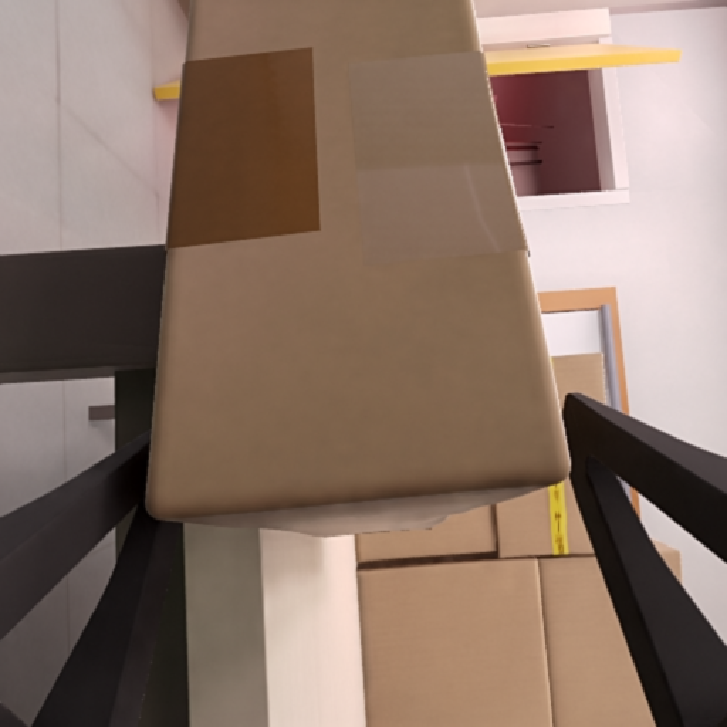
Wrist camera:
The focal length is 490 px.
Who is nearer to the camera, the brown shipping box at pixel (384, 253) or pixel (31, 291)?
The brown shipping box at pixel (384, 253).
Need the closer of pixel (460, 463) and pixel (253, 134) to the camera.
Pixel (460, 463).
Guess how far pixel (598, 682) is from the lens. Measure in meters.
Approx. 0.606 m.
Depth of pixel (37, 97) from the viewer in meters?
Approx. 1.214 m.
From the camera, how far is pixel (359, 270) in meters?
Approx. 0.091 m.
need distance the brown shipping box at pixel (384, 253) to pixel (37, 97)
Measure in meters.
Approx. 1.523 m.
